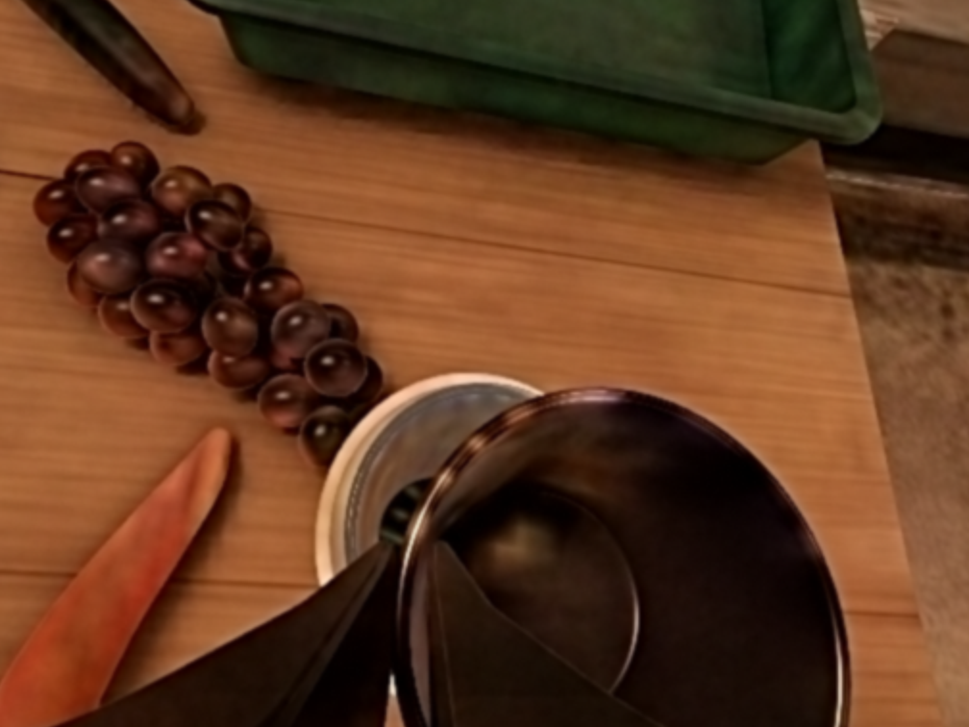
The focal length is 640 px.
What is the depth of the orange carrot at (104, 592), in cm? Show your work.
Real size ≈ 2.5 cm
Endpoints: (78, 575), (142, 617)
Size in pixels = sqrt((142 - 78)^2 + (617 - 575)^2) = 77 px
Distance from the camera = focal length * real size / size in pixels = 640 * 2.5 / 77 = 20.8 cm
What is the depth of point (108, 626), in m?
0.206
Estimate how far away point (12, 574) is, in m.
0.227
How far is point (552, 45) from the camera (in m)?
0.368
